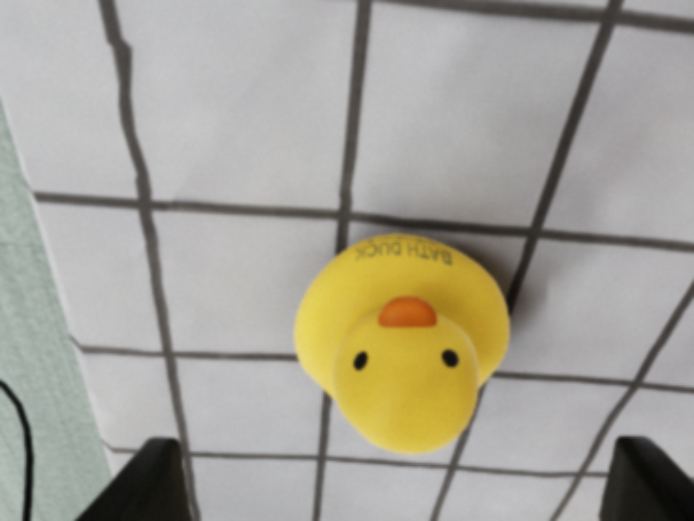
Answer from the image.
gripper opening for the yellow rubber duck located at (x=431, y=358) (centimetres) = 4.1
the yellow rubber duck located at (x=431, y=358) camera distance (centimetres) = 14.4
